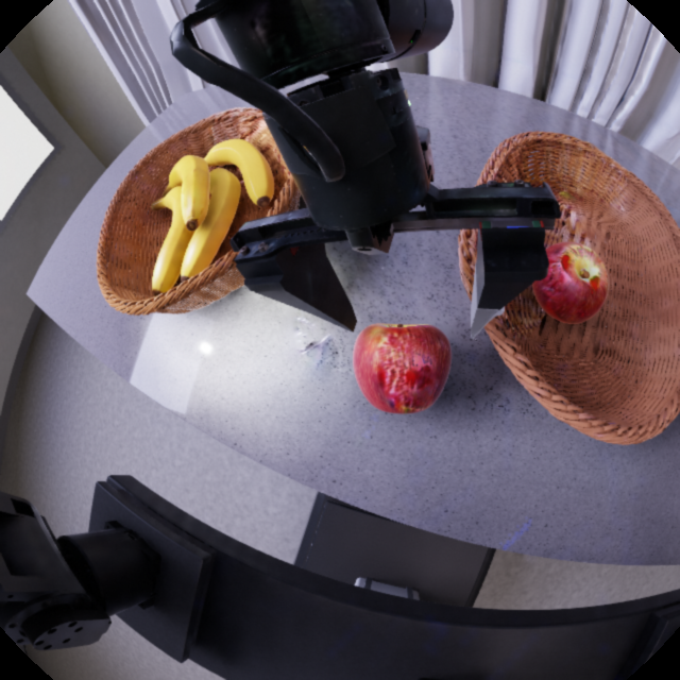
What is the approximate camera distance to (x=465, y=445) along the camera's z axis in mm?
236

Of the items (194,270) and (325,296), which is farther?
(194,270)

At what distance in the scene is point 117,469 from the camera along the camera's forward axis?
1.11 meters

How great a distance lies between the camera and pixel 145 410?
3.908 ft

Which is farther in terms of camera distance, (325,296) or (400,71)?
(400,71)

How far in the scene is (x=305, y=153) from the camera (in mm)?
91

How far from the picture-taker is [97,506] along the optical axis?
0.17 m

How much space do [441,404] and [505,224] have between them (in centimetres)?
17.7

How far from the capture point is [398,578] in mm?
615

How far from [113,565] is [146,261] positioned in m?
0.38

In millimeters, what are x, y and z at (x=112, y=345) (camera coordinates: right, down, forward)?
(-314, 8, 341)

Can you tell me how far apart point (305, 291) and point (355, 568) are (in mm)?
783

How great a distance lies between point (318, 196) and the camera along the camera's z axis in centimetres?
11.0

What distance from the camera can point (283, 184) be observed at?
14.51 inches

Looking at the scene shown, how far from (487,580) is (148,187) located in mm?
1422

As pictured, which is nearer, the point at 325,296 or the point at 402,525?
the point at 325,296

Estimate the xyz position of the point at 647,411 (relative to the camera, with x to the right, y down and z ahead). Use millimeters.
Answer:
(271, 63, 167)
